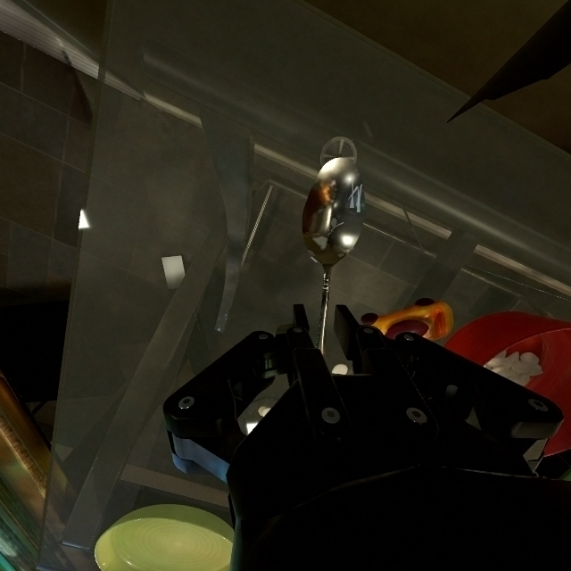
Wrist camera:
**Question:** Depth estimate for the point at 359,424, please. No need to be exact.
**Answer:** 7 centimeters

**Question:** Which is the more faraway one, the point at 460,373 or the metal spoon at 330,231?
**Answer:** the metal spoon at 330,231

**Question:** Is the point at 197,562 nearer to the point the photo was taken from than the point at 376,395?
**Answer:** no

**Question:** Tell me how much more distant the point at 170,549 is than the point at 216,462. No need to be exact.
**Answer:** 24 centimeters

